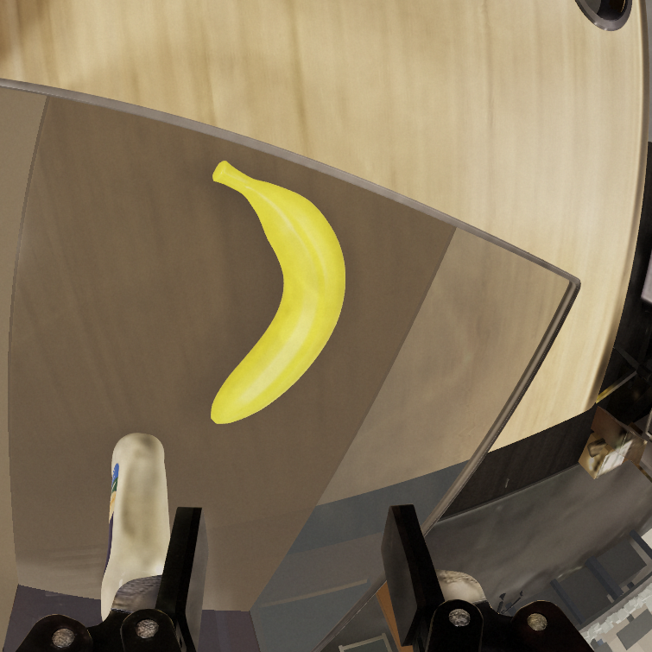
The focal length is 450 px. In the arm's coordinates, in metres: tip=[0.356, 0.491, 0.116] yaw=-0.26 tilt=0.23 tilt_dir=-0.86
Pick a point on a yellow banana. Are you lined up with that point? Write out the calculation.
Yellow banana: pixel (312, 240)
Going straight down, the gripper lands at: (229, 293)
Offset right in the picture ≈ 0.043 m
Offset up in the picture ≈ 0.041 m
Picture right, in the arm's axes = (cos(yaw), sin(yaw)) = (cos(-0.26), sin(-0.26)) = (0.966, -0.257)
Picture up, in the arm's axes = (-sin(yaw), cos(yaw)) = (0.257, 0.966)
Move = offset right * picture right + offset up * picture up = 0.043 * (0.966, -0.257) + 0.041 * (0.257, 0.966) = (0.052, 0.029) m
New position = tip + move = (0.356, 0.491) + (0.052, 0.029) = (0.408, 0.520) m
Distance to move = sqrt(0.052^2 + 0.029^2) = 0.060 m
Lined up (within 0.02 m)? 0.060 >= 0.02, so no
